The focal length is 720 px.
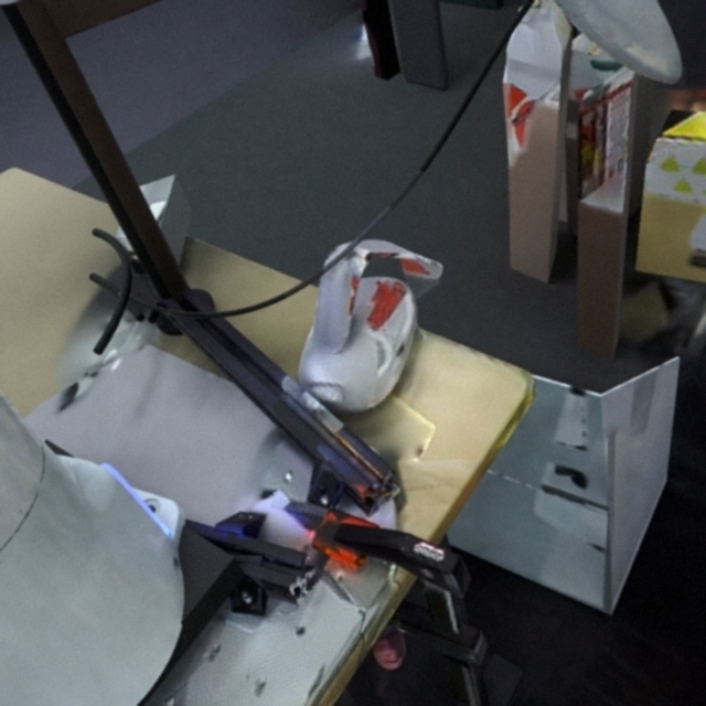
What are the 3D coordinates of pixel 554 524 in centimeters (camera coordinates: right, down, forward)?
(30.3, 25.8, 107.7)

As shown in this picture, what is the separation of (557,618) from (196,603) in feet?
3.05

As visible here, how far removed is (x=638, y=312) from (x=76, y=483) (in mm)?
1481

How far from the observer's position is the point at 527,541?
1158mm

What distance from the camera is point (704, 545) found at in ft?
4.02

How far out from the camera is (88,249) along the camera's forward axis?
2.733 ft

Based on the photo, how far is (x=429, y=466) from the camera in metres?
0.52

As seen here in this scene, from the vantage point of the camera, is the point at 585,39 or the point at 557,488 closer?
the point at 557,488

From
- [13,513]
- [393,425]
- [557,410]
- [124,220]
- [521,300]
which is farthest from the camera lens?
[521,300]

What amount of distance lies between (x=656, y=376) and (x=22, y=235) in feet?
2.88

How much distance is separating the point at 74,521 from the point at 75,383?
33.0cm

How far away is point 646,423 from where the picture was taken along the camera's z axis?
3.446 ft

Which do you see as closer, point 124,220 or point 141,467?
point 141,467

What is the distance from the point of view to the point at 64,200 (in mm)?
930

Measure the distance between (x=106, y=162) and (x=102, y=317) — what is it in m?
0.21

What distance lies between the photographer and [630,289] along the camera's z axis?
167.1 centimetres

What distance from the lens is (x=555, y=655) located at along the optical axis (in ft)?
3.79

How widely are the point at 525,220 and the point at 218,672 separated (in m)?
1.41

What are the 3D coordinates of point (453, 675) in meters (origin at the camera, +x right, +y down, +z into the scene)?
(0.077, 0.246, 0.546)

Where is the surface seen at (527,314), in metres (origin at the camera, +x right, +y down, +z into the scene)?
(0.412, -0.090, 1.686)

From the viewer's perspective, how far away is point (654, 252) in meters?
1.64

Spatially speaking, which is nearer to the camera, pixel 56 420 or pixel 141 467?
pixel 141 467

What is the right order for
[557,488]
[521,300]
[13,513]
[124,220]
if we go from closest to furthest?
[13,513] → [124,220] → [557,488] → [521,300]
